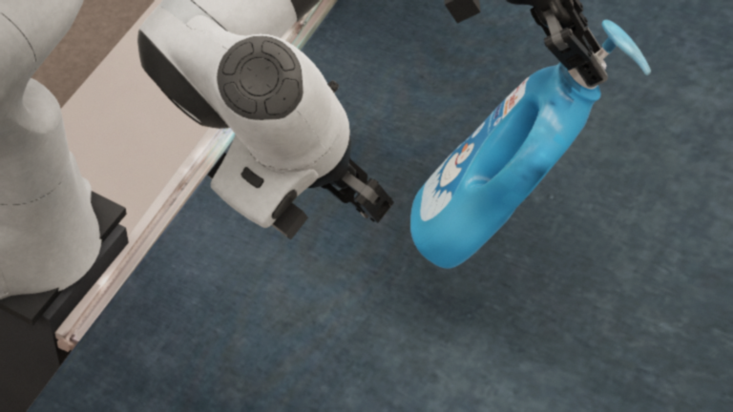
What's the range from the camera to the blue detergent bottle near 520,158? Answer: about 2.31 meters
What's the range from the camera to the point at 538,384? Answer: about 2.43 meters
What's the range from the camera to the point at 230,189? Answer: about 2.06 meters
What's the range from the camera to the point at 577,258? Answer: about 2.53 meters
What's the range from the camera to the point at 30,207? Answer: about 2.42 meters
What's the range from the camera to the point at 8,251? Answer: about 2.46 meters
